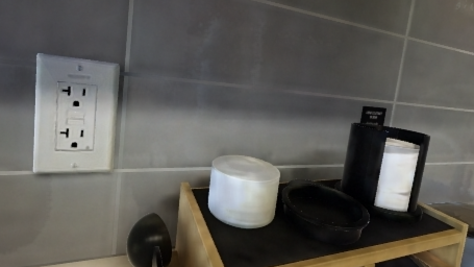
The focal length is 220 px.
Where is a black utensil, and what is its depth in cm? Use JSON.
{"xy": [152, 235], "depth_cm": 19.1}
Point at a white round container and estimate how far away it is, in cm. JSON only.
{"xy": [230, 184], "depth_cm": 17.7}
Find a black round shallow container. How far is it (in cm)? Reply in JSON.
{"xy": [324, 224], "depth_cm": 16.7}
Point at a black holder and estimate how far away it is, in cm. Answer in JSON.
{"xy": [391, 164], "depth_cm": 21.4}
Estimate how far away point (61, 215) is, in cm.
22.7
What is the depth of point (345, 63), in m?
0.315
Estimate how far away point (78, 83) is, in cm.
21.1
